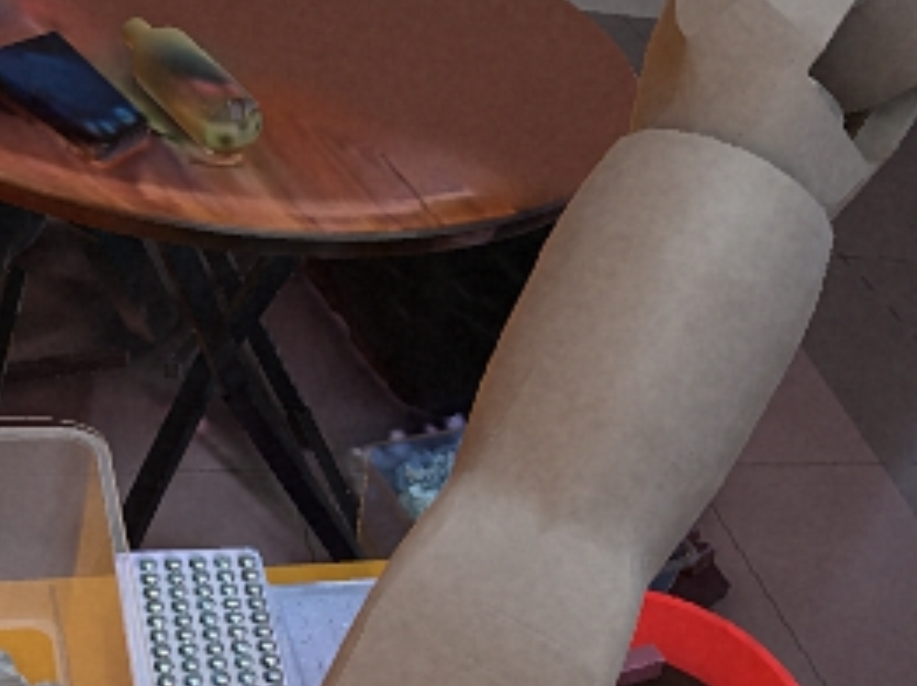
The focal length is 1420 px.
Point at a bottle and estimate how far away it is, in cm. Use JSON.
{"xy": [211, 92], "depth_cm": 97.8}
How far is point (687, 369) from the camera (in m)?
0.509
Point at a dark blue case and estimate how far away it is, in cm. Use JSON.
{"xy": [43, 89], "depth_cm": 101.2}
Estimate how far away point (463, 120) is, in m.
1.125
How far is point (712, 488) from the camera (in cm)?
52.9
